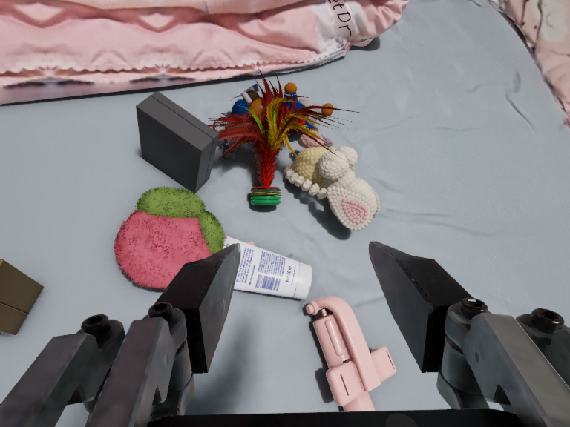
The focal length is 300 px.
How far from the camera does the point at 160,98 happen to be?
0.916 ft

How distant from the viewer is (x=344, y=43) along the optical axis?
525 mm

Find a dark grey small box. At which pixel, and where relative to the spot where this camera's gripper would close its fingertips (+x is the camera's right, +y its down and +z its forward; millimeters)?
[189, 147], offset (-95, -75, 137)

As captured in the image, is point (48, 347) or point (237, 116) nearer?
point (48, 347)

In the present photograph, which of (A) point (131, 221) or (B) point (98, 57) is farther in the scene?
(B) point (98, 57)

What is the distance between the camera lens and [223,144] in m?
0.375

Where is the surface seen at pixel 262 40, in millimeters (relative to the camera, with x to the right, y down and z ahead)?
(-34, -259, 454)

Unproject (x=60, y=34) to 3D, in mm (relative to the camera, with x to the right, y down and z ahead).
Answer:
(-236, -189, 320)

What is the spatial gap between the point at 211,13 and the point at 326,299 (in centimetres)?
38.3

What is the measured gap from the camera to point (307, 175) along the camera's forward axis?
1.169 feet

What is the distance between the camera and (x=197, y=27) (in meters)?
0.391

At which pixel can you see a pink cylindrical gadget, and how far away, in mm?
[350, 343], 282 mm

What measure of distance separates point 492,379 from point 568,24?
49.29 inches

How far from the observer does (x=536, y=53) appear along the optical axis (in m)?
0.895

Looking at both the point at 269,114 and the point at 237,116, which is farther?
the point at 237,116

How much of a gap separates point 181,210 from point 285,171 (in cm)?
14.5

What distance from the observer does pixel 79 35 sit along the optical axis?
329 mm

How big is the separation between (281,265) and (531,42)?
1.104 metres

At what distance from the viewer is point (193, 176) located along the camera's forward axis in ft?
1.011
